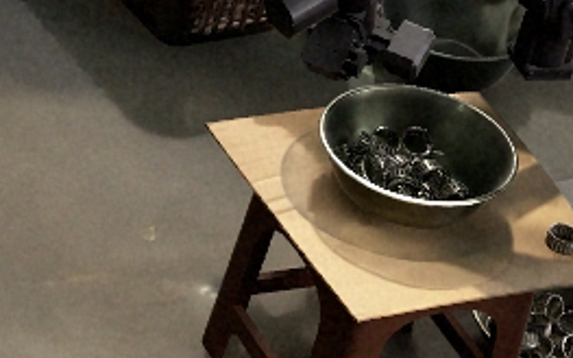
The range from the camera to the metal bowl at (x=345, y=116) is 2.9 metres.
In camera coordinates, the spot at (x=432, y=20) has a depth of 3.7 metres.
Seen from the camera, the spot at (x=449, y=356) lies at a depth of 3.2 metres.
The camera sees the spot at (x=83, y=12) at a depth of 3.6 metres.
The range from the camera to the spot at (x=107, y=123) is 3.4 metres.
